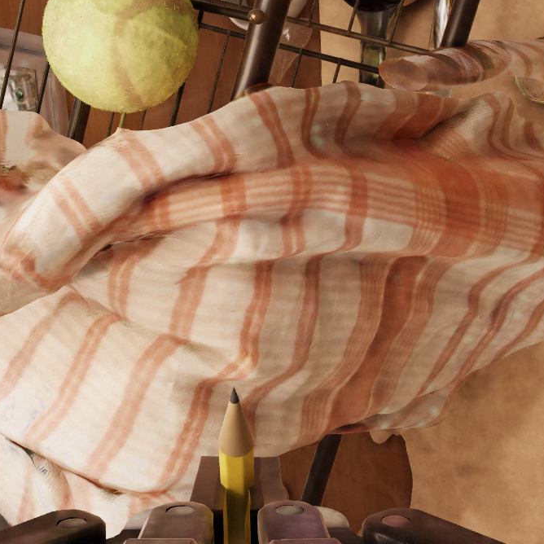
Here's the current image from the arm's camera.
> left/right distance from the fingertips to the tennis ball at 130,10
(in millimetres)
44 millimetres to the left
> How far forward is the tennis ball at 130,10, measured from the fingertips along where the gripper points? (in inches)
around 5.0 inches
